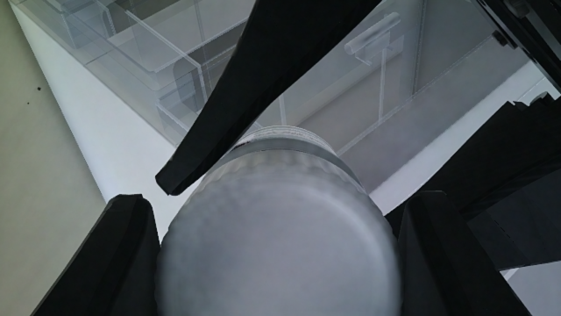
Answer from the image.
Q: Need depth of pixel (x=286, y=231) from the camera. (Unit: m) Number only.
A: 0.083
Q: pixel (x=96, y=79) further from lens than pixel (x=289, y=42)
(yes/no)
A: Yes
Q: Estimate the distance from the camera to pixel (x=501, y=240). (Unit: m) Number only.
A: 0.108
Q: More than 0.06 metres between the camera and pixel (x=509, y=108)? (yes/no)
A: Yes
Q: Quick sanity check: pixel (x=310, y=287) more than 0.2 metres out from the camera? (yes/no)
A: No
Q: Pixel (x=542, y=29) is how far from the camera (m)? Number only.
A: 0.092
